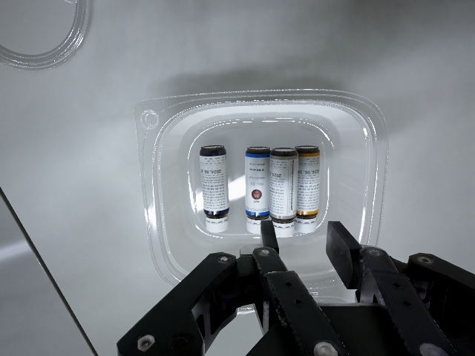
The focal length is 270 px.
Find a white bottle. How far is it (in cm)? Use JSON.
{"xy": [261, 185], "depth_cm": 23.7}
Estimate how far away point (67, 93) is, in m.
0.251
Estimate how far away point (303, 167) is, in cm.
23.4
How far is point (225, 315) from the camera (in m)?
0.116
